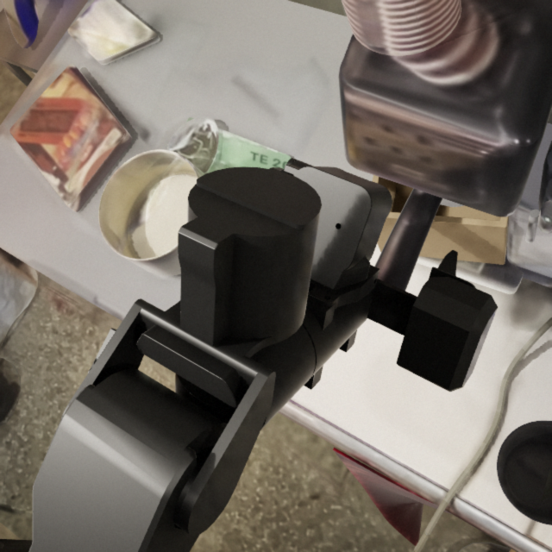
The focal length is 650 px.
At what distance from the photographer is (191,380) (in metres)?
0.29

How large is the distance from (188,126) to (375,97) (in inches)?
24.80

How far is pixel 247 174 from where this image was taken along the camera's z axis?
295 millimetres

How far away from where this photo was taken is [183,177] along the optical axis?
41.37 inches

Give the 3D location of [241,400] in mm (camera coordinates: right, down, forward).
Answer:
(-15, 53, 279)

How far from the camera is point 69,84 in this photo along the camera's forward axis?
1.18m

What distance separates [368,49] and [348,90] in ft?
0.12

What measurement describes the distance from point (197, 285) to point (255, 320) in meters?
0.03

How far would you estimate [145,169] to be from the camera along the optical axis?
102.1 cm

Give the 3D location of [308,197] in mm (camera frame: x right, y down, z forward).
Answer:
(14, -34, 282)

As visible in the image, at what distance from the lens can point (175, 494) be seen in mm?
256

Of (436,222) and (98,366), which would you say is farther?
(436,222)

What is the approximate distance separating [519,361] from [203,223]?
50.9 cm

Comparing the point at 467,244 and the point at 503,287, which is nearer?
the point at 467,244

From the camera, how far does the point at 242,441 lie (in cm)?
27.4

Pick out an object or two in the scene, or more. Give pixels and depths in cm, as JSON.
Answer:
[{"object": "cord", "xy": [428, 531], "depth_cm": 64.7}, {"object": "food packet", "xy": [61, 153], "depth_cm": 112.9}]

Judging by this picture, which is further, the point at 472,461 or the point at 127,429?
the point at 472,461

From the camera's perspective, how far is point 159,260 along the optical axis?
3.074 feet
